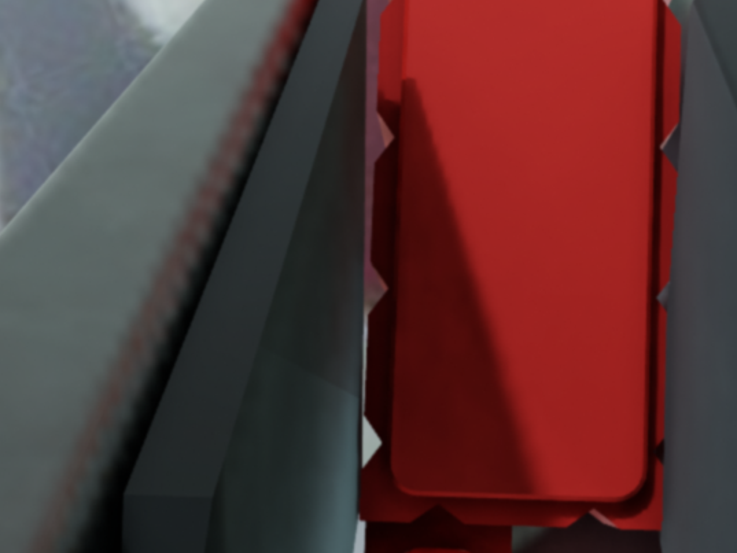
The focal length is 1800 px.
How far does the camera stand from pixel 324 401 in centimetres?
7.1

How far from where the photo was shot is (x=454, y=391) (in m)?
0.09

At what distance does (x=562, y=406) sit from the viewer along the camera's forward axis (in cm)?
9.1

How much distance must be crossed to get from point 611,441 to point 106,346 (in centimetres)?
4.9

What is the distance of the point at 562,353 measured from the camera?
91 millimetres

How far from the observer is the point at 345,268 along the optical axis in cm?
7.9

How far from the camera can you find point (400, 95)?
0.10 m

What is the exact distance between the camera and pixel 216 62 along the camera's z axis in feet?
0.23

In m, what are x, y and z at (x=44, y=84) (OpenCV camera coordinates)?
(-0.021, -0.013, 0.119)

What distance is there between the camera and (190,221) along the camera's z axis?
0.06 meters

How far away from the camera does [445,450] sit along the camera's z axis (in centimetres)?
9.1

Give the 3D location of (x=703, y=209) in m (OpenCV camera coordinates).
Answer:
(0.015, -0.003, 0.079)

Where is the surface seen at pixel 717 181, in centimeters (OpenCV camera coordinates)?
(1.5, -0.4, 7.5)
